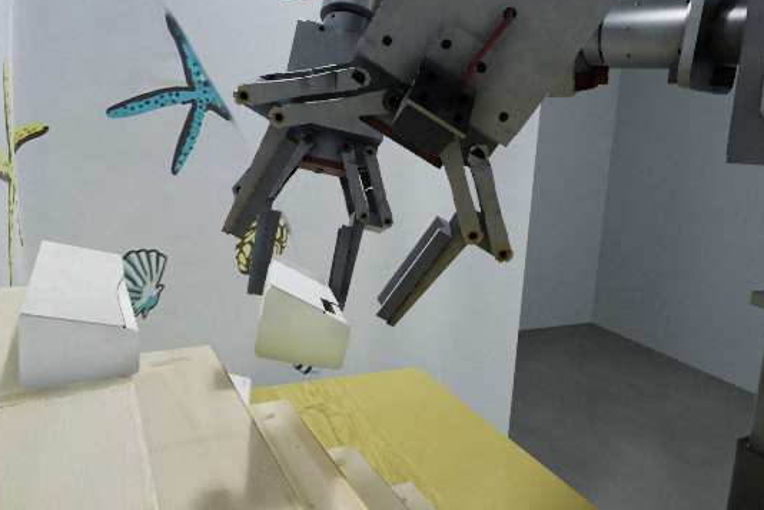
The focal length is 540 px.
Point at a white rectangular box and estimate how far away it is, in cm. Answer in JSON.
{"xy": [90, 335], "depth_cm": 24.6}
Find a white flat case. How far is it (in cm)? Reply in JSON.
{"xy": [292, 330], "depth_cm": 28.0}
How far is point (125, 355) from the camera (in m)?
0.255
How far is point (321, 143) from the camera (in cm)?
40.5
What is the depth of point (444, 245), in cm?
27.6
